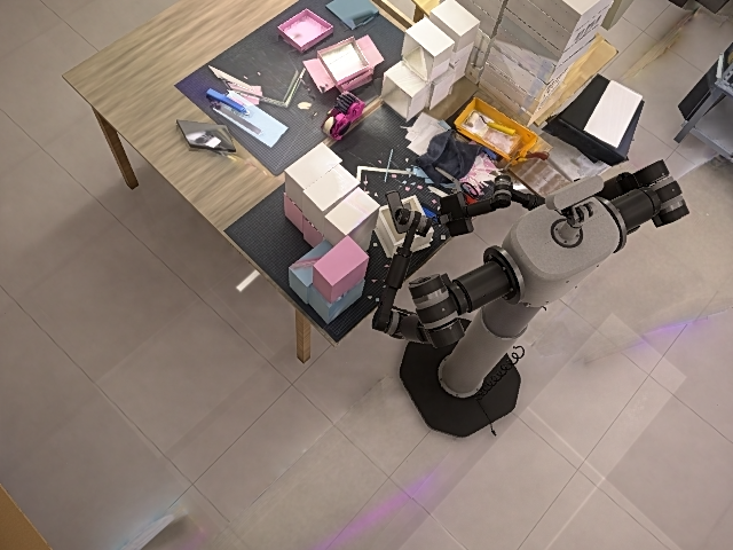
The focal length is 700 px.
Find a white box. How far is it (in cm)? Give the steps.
Pixel: (328, 189)
Edges: (307, 218), (348, 171)
Size in pixels = √((348 - 307)² + (218 - 171)²) = 62 px
Real size ≈ 21.7 cm
Depth = focal length · real size / size in pixels = 700 · 21.7 / 62 = 245.0 cm
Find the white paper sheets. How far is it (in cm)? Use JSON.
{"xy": [417, 139], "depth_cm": 279.8}
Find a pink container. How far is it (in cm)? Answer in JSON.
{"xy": [347, 64], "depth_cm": 287.9}
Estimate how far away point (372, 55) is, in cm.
289.8
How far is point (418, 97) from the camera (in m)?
2.745
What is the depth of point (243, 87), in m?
2.836
